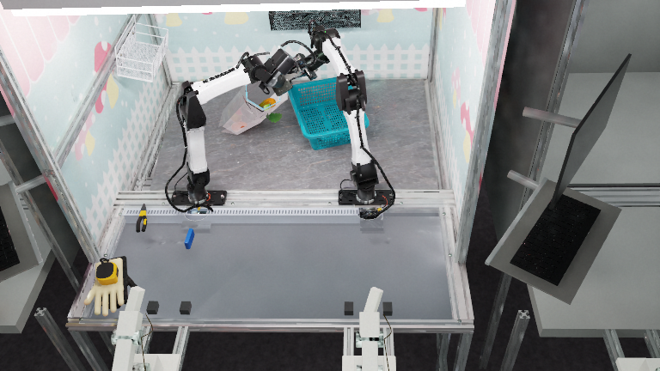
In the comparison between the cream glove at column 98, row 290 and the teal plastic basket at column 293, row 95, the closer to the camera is the cream glove.
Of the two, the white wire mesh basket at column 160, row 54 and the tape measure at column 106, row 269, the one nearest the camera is the tape measure.
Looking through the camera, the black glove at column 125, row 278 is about 1.93 meters away.
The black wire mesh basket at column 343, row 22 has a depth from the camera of 2.41 meters.
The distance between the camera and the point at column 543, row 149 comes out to 1.67 meters.
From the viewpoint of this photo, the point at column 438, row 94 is 2.59 meters away.
